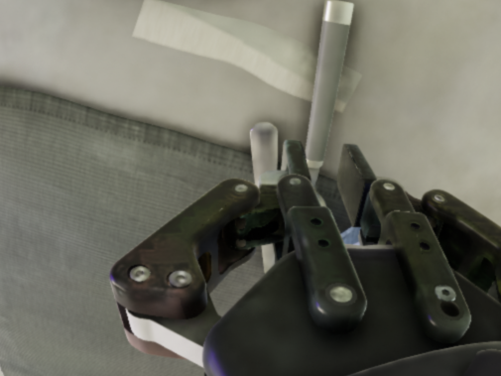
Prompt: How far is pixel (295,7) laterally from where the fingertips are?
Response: Left by 8 mm.

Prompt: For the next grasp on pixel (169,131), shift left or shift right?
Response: Left.

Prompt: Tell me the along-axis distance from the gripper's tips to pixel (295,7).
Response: 50 mm.

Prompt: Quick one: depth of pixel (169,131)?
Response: 209 mm.

